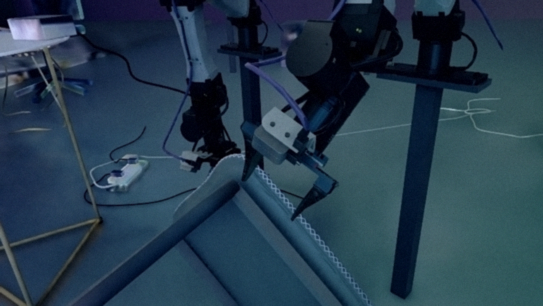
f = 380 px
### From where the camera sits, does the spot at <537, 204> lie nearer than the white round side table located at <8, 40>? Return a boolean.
false

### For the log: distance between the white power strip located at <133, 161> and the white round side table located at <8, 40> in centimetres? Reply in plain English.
roughly 84.8 centimetres

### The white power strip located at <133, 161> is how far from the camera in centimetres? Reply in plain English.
Estimated at 175.1 centimetres.

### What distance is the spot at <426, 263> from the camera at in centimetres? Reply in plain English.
I'd say 113.9 centimetres.

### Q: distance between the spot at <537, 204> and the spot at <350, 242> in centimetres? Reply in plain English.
Roughly 75.6 centimetres in a straight line.

